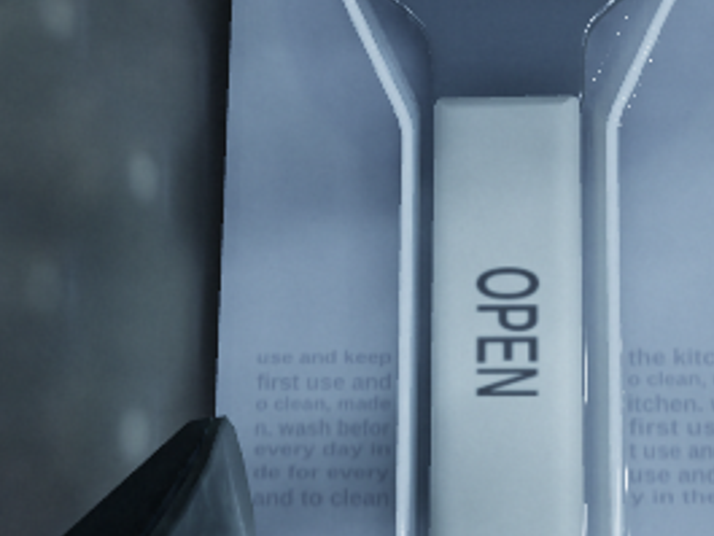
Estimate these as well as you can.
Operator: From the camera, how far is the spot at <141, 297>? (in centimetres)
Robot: 16.3 cm
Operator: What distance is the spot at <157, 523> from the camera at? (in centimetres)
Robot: 8.9 cm
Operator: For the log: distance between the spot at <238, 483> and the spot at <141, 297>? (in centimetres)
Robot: 5.9 cm
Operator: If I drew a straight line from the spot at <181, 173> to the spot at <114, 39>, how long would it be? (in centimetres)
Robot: 2.0 cm
